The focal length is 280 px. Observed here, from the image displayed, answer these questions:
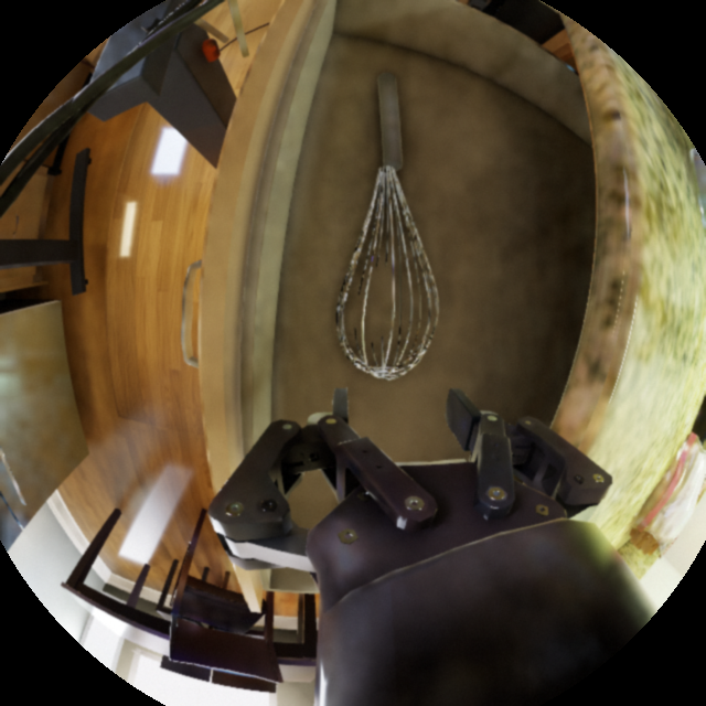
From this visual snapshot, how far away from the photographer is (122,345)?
2.913 ft

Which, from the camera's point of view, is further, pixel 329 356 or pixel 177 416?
pixel 177 416

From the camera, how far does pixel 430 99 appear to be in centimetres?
19.0

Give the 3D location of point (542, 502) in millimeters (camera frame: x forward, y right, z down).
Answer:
(65, 61, 48)

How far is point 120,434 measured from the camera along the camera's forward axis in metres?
0.992

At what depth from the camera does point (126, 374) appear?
3.026 ft

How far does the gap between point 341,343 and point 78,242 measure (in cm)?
128.6

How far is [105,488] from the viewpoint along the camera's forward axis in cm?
106.8

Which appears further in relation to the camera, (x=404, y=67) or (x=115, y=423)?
(x=115, y=423)

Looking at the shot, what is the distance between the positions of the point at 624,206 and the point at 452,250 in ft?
0.547

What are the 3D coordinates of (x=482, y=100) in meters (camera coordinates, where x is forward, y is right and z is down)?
(0.192, 0.146, -0.283)

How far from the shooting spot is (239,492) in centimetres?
7.0

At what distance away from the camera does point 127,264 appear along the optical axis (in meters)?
0.802

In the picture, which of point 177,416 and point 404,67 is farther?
point 177,416

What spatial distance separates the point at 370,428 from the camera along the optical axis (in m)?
0.282

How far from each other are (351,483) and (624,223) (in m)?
0.195

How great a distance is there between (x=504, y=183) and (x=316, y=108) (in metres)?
0.206
